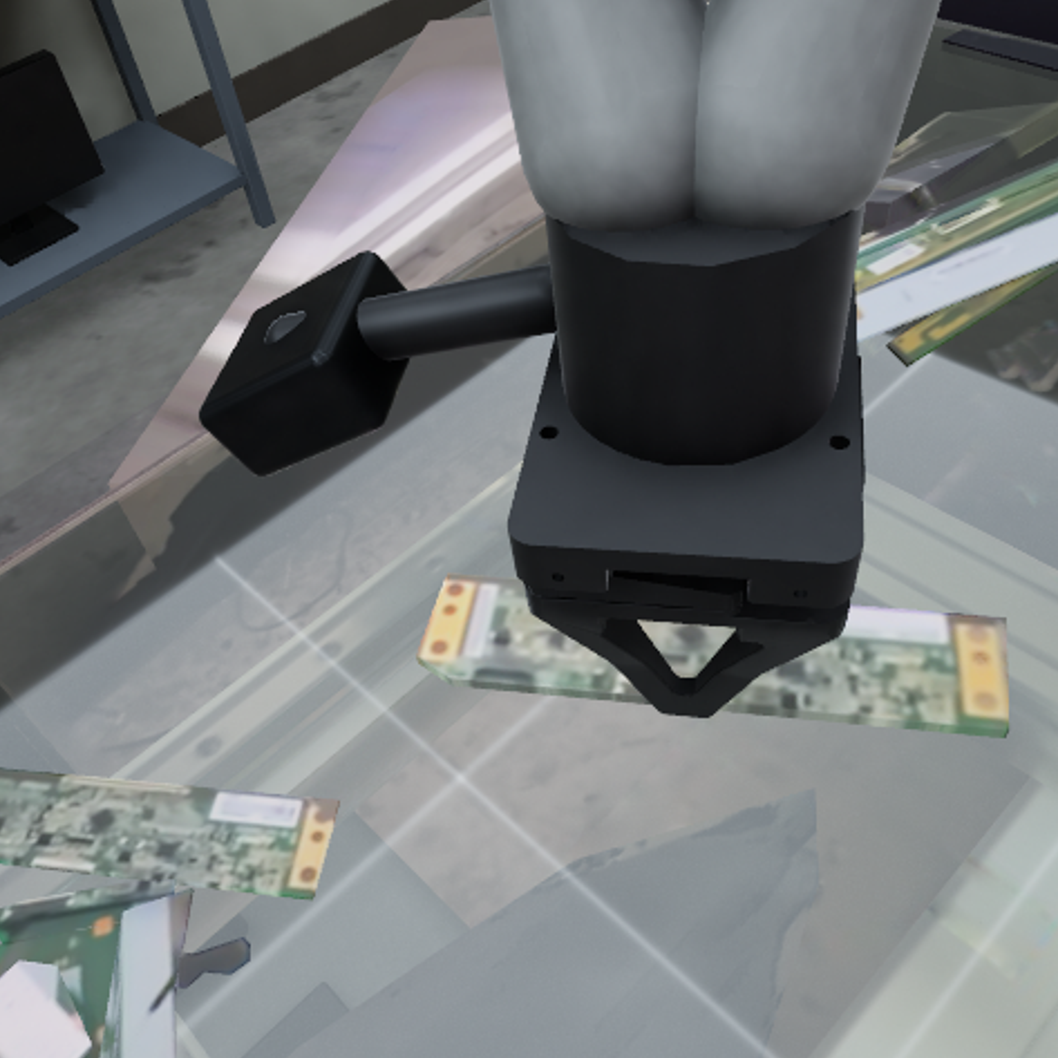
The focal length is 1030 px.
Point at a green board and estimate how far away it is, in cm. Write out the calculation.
Pixel: (41, 833)
Edge pixels: (105, 876), (117, 778)
Size in the image = √((117 - 105)² + (876 - 778)²) = 99 px
Real size ≈ 3.5 cm
Distance from the camera = focal length × real size / size in the image = 1030 × 3.5 / 99 = 36.4 cm
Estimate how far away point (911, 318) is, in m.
0.460
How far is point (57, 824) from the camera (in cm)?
35.0
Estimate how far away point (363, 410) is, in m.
0.217
